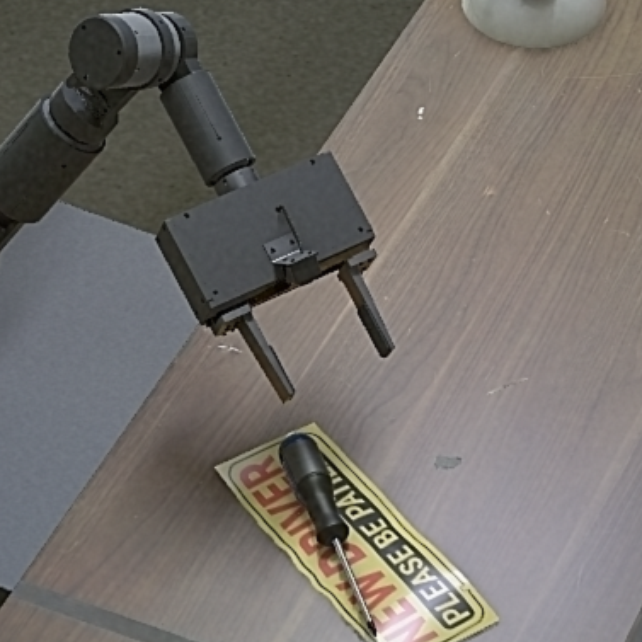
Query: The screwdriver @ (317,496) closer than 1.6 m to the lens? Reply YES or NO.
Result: NO.
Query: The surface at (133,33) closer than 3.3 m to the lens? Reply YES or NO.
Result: YES.
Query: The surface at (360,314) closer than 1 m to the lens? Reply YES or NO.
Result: NO.
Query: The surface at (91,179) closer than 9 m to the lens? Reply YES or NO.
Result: YES.
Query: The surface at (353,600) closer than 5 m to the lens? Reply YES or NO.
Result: YES.
